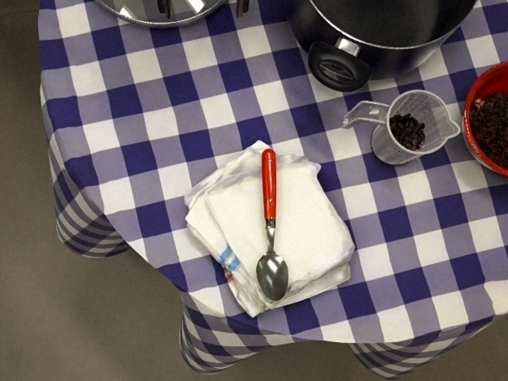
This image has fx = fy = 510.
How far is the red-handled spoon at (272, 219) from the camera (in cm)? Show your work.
Actual size: about 19.2 cm
Endpoints: (272, 149), (272, 300)
Size in the image = 300 - 149 = 151 px
Depth = focal length * actual size / size in the image = 510 * 19.2 / 151 = 64.8 cm
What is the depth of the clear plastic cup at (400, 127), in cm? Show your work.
Actual size: about 7.8 cm
Endpoints: (391, 103), (412, 159)
Size in the image = sqrt((412 - 391)^2 + (159 - 103)^2) = 60 px
Depth = focal length * actual size / size in the image = 510 * 7.8 / 60 = 66.3 cm
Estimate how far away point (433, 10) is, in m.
0.75
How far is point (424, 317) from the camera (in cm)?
70.3
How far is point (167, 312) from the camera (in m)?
1.41
